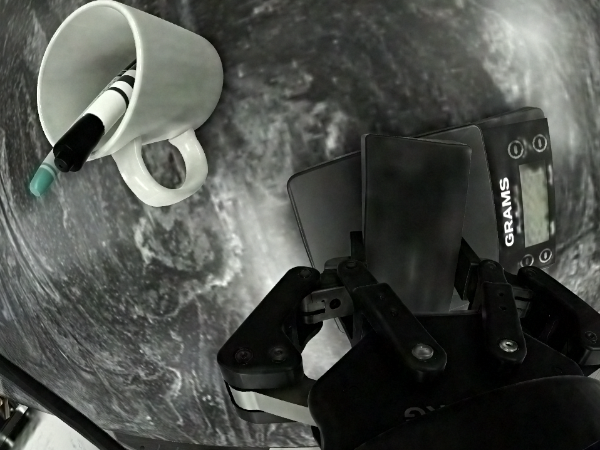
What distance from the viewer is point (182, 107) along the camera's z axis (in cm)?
15.8

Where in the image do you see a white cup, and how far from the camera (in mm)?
(68, 74), 133 mm

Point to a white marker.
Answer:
(40, 182)

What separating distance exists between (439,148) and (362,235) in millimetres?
59

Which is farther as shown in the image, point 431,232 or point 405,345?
point 431,232

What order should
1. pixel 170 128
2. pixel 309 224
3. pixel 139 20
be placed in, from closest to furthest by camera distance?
1. pixel 139 20
2. pixel 170 128
3. pixel 309 224

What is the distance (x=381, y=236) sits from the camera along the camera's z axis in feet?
0.457

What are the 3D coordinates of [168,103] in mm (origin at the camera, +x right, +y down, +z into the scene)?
(-68, -63, 141)

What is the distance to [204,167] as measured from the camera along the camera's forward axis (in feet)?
0.647

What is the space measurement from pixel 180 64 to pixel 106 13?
5.4cm

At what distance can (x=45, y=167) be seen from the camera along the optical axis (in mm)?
107

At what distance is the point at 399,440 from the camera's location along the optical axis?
3.7cm

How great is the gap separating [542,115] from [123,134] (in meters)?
0.244

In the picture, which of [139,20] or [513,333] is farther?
[139,20]

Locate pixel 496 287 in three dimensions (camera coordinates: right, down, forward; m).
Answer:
(0.068, 0.021, 0.090)

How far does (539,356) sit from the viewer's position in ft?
0.212

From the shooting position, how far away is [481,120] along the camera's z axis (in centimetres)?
17.2

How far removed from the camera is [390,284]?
14.8 cm

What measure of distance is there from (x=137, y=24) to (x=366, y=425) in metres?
0.164
